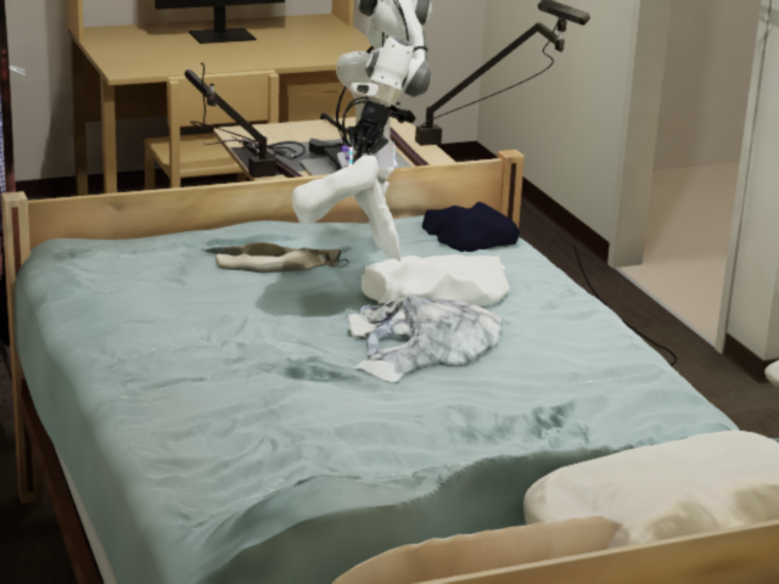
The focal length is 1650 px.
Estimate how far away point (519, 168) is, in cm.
513.2
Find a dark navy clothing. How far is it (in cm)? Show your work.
Pixel: (461, 232)
Endpoints: (428, 233), (513, 221)
Size in pixels = sqrt((513 - 428)^2 + (233 - 221)^2) = 86 px
Actual size ≈ 25.9 cm
Distance from the camera = focal length * actual size / size in pixels = 1650 * 25.9 / 86 = 496.9 cm
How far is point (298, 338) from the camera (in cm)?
429.5
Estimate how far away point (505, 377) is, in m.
4.145
